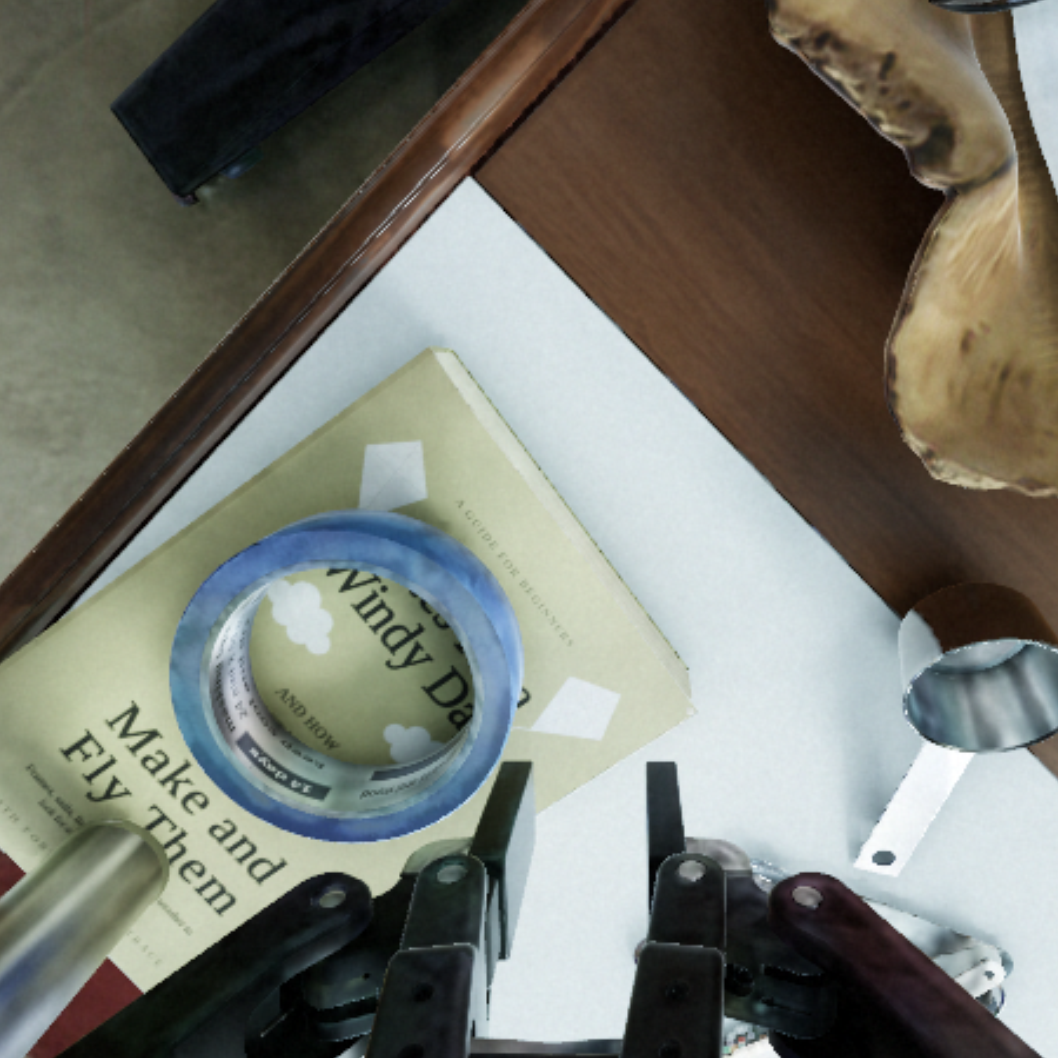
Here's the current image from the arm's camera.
Input: check: width of the blue tape roll < 200 mm?
A. Yes
B. No
Output: A. Yes
